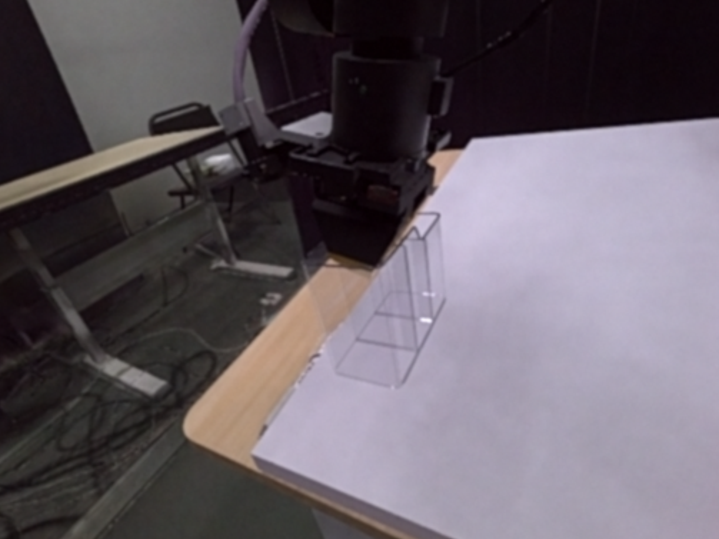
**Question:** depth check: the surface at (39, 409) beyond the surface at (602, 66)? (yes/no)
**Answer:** No

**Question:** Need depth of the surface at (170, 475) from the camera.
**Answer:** The depth is 0.96 metres.

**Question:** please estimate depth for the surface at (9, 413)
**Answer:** About 1.26 metres.

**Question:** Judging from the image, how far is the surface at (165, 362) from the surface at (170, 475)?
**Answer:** About 0.52 metres apart.

